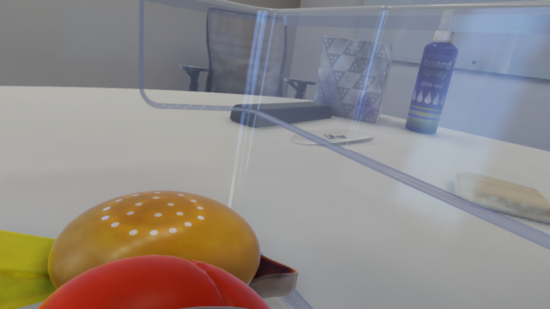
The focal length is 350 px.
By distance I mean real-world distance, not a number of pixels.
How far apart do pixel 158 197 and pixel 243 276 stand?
46mm

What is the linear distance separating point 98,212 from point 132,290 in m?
0.073

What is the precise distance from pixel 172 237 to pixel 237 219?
31 millimetres

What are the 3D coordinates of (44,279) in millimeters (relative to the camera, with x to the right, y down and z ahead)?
(-77, 42, 117)

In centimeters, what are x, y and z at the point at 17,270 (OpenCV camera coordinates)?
(-8.2, 3.7, 11.2)

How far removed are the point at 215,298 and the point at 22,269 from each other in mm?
86

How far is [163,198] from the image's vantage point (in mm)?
134

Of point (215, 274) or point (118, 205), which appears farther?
point (118, 205)

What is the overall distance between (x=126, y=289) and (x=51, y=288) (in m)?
0.079

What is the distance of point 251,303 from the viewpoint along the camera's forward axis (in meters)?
0.070

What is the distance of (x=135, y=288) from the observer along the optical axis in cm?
6.2

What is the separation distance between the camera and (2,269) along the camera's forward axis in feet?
0.358

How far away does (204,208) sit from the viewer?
0.133 m

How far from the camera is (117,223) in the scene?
0.115m

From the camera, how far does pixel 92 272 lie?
6.9cm

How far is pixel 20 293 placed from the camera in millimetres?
114

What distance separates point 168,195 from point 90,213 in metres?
0.028

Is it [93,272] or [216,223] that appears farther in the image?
[216,223]

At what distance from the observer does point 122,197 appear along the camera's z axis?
0.136 metres

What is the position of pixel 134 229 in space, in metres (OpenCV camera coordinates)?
(-0.045, 0.024, 0.113)

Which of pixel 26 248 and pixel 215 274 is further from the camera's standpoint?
pixel 26 248
